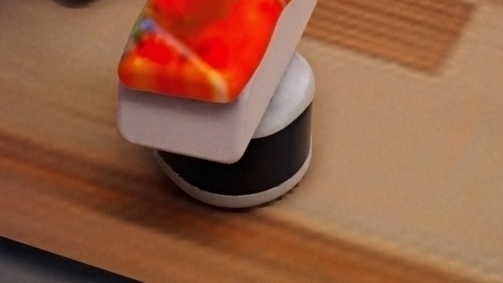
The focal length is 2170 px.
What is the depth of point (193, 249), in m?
0.50
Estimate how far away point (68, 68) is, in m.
0.54
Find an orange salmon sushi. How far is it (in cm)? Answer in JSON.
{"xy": [220, 73], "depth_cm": 46.9}
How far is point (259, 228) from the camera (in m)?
0.50
